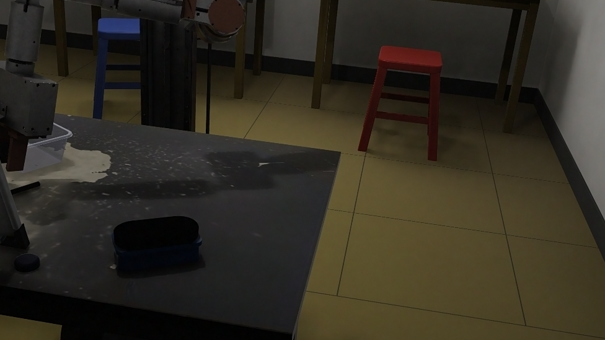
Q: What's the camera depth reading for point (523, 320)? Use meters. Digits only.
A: 2.24
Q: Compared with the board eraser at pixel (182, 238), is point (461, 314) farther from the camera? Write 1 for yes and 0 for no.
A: 1
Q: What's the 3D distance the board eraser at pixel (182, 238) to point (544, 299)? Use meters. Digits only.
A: 1.72
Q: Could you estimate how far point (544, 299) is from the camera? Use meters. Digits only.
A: 2.36
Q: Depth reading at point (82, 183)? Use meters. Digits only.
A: 1.21
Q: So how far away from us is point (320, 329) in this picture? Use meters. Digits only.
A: 2.11
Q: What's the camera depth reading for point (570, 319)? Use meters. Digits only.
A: 2.26
